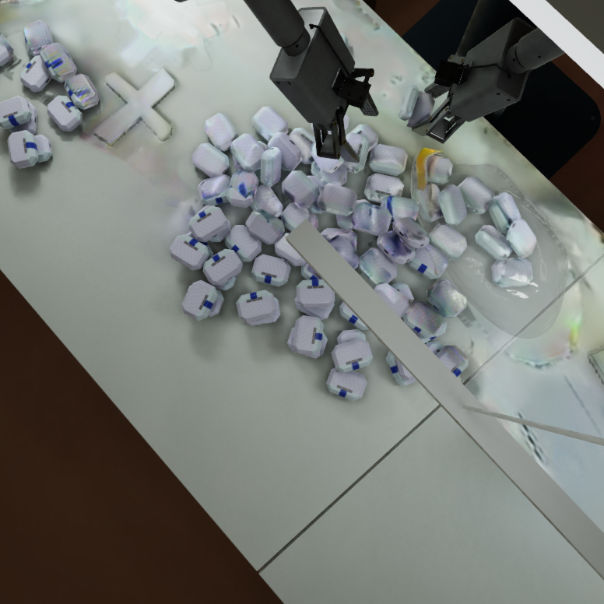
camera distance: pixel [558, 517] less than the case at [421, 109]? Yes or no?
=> Yes
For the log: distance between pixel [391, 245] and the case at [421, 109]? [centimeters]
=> 23.1 cm
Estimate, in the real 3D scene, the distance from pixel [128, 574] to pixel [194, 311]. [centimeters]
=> 109.7 cm
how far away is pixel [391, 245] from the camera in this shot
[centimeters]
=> 82.0 cm
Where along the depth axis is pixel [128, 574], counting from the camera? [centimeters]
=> 153.1 cm
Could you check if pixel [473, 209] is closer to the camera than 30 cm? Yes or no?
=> No
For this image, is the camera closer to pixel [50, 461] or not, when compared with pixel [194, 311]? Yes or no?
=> No
